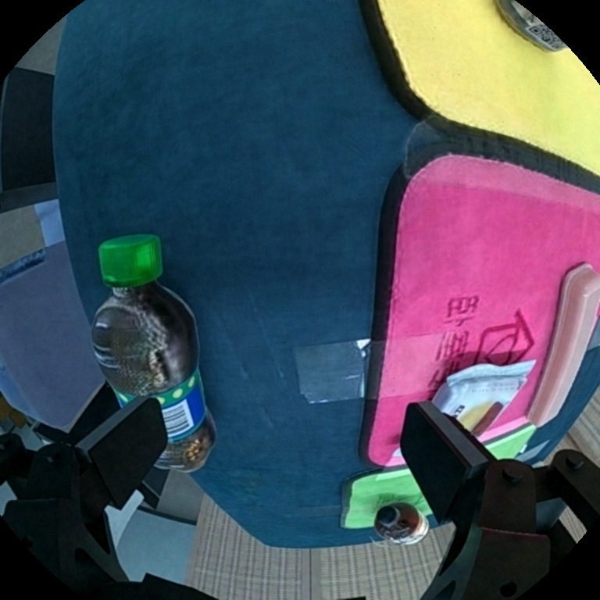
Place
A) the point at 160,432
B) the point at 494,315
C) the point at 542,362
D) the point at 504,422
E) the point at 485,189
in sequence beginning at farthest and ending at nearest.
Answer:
1. the point at 504,422
2. the point at 542,362
3. the point at 494,315
4. the point at 485,189
5. the point at 160,432

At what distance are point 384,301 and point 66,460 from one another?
0.489 feet

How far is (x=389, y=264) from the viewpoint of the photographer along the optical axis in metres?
0.127

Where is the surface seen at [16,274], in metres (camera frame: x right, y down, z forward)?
(-0.407, -0.036, 0.197)

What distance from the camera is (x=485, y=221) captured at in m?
0.114

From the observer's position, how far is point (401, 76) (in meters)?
0.084

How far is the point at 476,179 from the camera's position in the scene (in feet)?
0.344

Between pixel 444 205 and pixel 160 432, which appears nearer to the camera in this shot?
pixel 160 432

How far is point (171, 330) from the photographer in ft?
0.338

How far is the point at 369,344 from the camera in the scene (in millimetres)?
152

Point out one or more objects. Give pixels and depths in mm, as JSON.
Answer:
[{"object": "dark brown tea bottle", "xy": [403, 530], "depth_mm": 216}, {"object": "long pink block", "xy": [578, 287], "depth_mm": 111}]

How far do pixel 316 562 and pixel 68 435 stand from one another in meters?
0.885

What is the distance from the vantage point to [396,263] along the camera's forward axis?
12.7 cm

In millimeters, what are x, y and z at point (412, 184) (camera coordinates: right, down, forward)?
(56, -57, 109)

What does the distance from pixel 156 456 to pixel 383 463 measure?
9.15 inches

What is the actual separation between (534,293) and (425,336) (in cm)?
10.1

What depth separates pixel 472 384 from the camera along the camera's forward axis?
0.456ft

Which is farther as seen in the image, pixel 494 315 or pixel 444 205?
pixel 494 315
